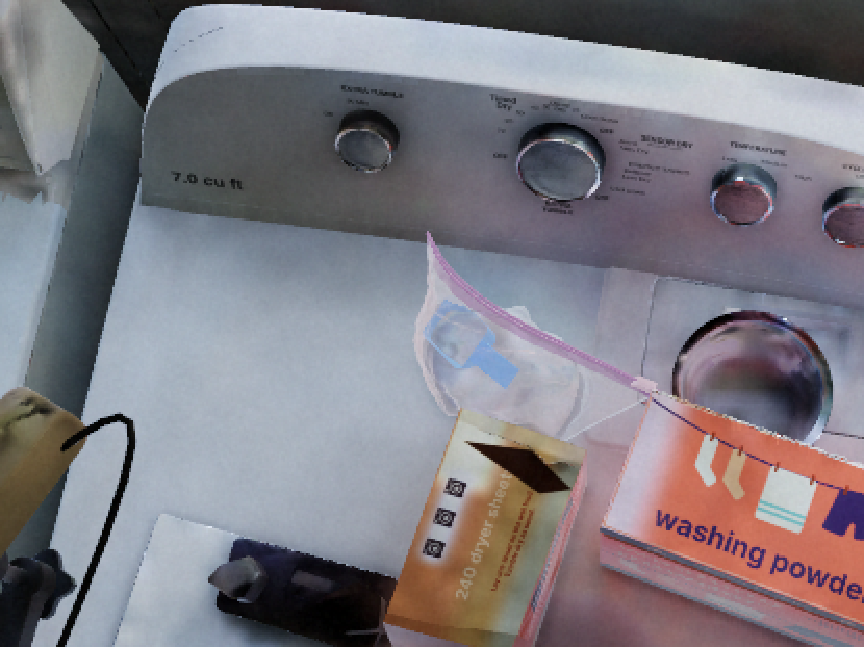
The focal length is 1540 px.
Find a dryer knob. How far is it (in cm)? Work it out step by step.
Position in the image: (357, 144)
Endpoints: (337, 133), (397, 148)
Size in the image = sqrt((397 - 337)^2 + (148 - 133)^2) = 62 px
True size: about 4.9 cm
Depth = focal length * true size / size in the image = 1540 * 4.9 / 62 = 121.7 cm
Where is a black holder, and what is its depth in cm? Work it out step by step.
Position in the image: (354, 612)
Endpoints: (289, 631), (309, 555)
Size in the image = sqrt((309 - 289)^2 + (631 - 555)^2) = 79 px
True size: about 6.2 cm
Depth = focal length * true size / size in the image = 1540 * 6.2 / 79 = 120.9 cm
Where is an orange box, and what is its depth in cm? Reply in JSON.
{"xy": [729, 502], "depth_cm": 103.9}
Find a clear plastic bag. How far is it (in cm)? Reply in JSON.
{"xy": [467, 369], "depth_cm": 123.1}
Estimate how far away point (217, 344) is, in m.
1.314
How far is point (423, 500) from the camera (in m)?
1.269
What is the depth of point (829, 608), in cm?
101.6
